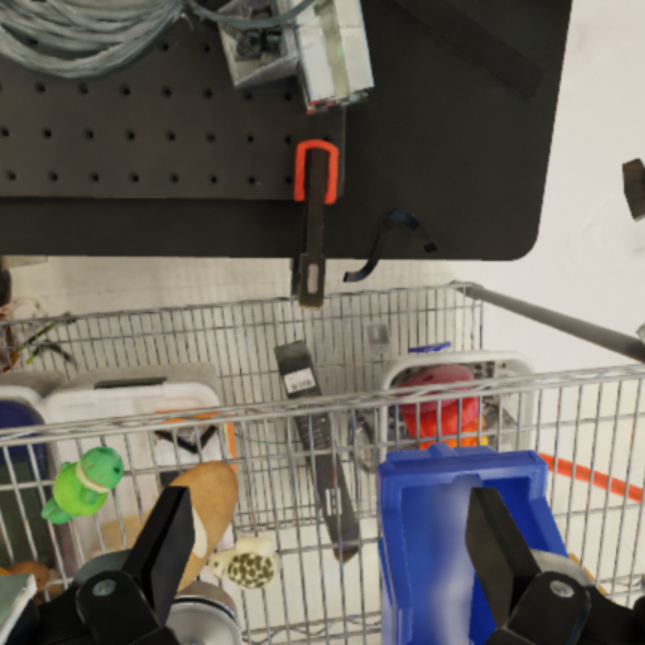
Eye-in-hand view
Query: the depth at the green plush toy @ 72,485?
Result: 39.6 cm
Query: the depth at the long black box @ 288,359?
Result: 91.5 cm
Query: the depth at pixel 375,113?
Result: 36.0 cm
